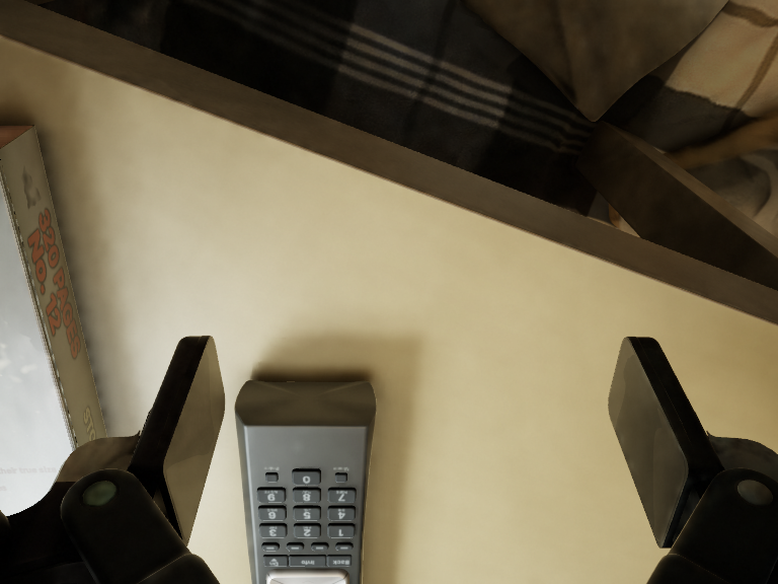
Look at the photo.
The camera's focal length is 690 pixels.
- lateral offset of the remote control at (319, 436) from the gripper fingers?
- 31 mm left
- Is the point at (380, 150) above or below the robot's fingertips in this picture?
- Above
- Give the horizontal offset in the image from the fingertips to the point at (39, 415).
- 124 mm left
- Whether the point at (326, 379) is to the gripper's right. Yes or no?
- No
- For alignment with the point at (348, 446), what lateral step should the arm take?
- 21 mm left
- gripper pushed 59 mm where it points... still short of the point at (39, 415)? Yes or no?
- No
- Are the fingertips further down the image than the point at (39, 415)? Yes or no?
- No
